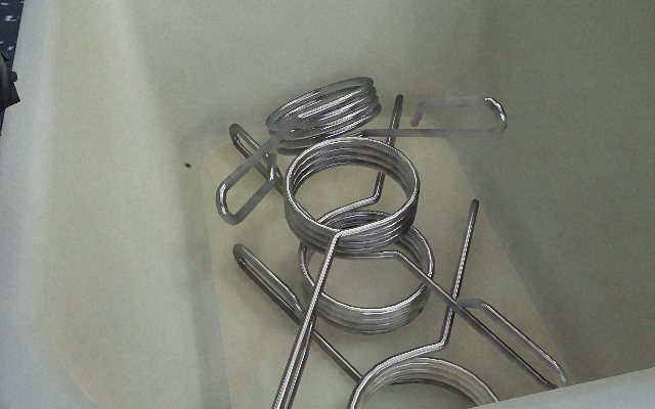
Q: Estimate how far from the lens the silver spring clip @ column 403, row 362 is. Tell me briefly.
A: About 23.9 cm.
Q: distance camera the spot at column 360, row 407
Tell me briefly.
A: Around 23.6 cm.
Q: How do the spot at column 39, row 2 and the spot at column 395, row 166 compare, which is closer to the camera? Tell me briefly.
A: The spot at column 39, row 2, it seems.
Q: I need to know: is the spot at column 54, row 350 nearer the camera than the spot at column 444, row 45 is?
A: Yep
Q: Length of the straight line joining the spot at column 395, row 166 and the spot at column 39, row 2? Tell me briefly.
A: roughly 16.7 cm
